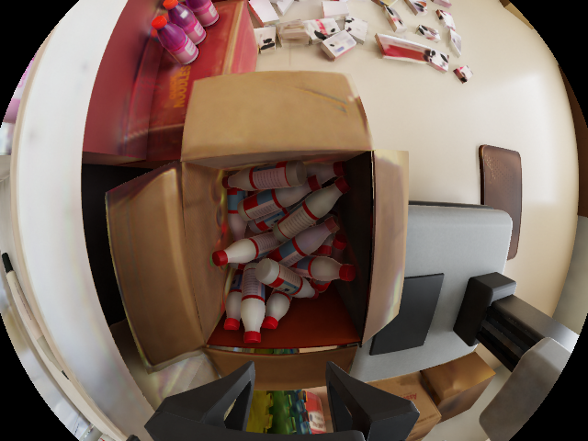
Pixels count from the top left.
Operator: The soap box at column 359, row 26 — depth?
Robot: ~437 millimetres
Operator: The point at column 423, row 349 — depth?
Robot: ~402 millimetres
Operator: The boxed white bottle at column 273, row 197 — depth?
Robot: ~337 millimetres
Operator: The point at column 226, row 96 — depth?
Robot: ~220 millimetres
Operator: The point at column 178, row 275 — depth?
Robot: ~229 millimetres
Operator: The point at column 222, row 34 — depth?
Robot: ~282 millimetres
